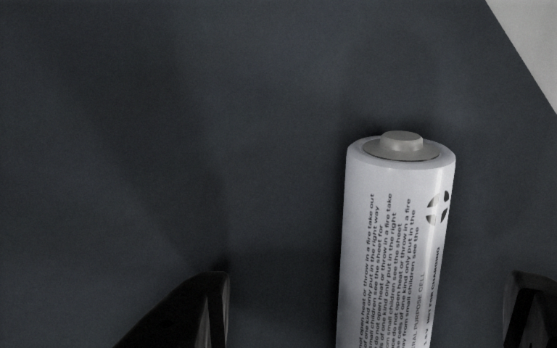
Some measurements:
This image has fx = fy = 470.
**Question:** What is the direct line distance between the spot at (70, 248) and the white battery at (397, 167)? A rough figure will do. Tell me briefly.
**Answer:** Looks like 2 inches.

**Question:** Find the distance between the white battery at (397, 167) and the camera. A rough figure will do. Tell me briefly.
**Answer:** The camera is 2 inches from the white battery at (397, 167).

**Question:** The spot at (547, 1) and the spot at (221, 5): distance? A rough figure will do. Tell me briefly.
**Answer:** I'd say 2 inches.

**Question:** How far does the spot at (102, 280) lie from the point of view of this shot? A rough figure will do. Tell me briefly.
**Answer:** Approximately 3 inches.

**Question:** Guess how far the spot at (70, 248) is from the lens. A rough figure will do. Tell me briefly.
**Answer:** Maybe 3 inches.

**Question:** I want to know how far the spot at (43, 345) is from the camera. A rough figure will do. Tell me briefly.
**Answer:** Roughly 3 inches from the viewpoint.

